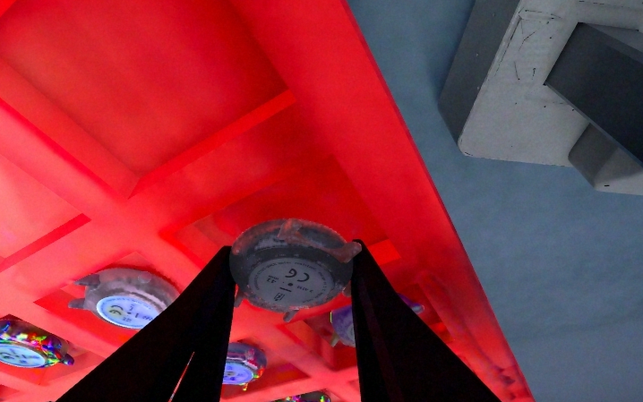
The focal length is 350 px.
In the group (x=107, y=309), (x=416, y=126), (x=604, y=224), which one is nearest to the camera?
(x=107, y=309)

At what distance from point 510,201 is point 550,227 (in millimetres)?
246

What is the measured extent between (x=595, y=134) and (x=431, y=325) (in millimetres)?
834

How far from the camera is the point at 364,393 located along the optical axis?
104 mm

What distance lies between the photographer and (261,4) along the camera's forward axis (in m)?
0.08

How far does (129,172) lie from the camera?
0.399 ft

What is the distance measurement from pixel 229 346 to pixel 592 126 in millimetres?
921

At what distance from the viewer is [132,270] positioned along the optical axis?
6.06 inches

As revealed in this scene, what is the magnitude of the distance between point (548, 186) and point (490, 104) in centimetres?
64.4

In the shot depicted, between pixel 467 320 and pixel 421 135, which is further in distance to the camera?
pixel 421 135

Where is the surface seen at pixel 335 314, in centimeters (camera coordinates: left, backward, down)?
(-0.7, -17.3, 5.6)

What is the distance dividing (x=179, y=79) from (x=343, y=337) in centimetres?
14.0

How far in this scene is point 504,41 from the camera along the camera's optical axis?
2.260ft

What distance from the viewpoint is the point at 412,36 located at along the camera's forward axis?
906 millimetres

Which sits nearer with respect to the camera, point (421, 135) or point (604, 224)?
point (421, 135)

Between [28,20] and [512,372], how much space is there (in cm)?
26.3

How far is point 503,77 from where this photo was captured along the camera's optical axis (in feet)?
2.42

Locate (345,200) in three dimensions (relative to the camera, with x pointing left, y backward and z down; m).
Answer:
(-0.009, -0.132, 0.000)

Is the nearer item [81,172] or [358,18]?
[81,172]

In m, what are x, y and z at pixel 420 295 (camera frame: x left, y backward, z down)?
(-0.048, -0.173, 0.046)

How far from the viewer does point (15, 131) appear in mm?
99

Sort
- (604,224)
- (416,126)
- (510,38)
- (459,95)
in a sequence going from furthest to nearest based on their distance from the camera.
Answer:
1. (604,224)
2. (416,126)
3. (459,95)
4. (510,38)

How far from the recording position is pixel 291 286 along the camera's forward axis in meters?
0.12
